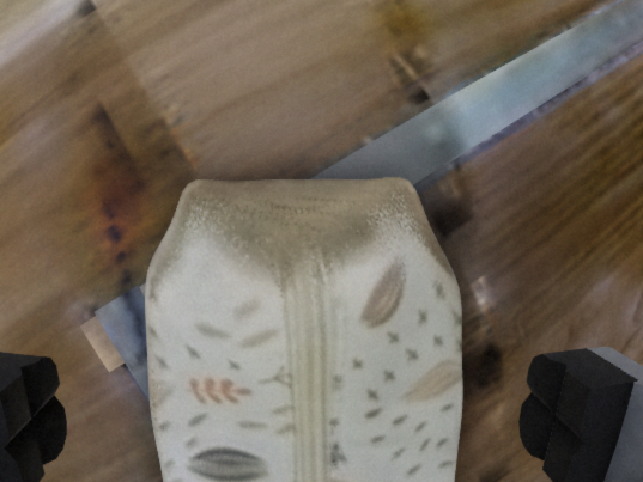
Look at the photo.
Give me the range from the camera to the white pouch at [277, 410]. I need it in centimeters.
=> about 11.6cm
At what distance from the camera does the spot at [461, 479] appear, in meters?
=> about 0.138m
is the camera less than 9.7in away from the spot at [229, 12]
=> yes
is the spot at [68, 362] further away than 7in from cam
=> no
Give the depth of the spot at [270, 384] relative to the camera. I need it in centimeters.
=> about 11.3cm
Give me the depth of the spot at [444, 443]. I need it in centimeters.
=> about 12.5cm
